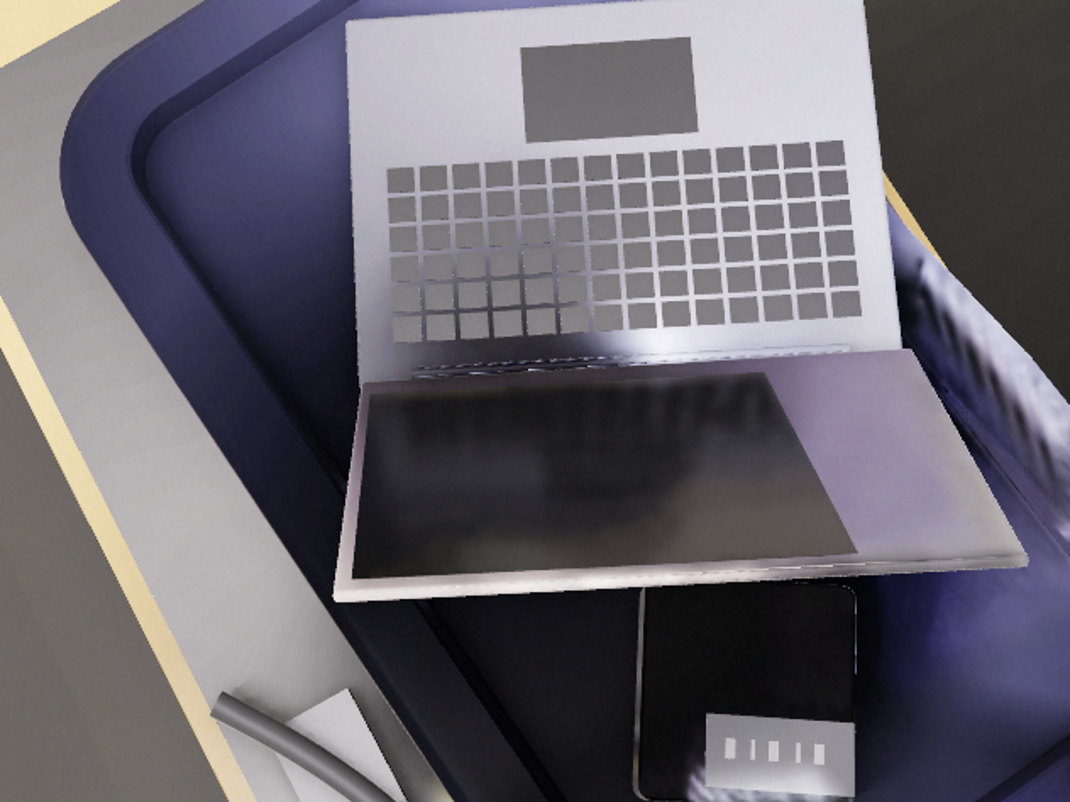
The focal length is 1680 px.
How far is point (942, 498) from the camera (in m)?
0.781
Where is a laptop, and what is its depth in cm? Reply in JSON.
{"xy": [664, 205], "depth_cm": 96.2}
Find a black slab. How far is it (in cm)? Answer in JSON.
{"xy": [777, 703], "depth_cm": 86.8}
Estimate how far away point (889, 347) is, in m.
0.937
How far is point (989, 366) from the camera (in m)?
0.936
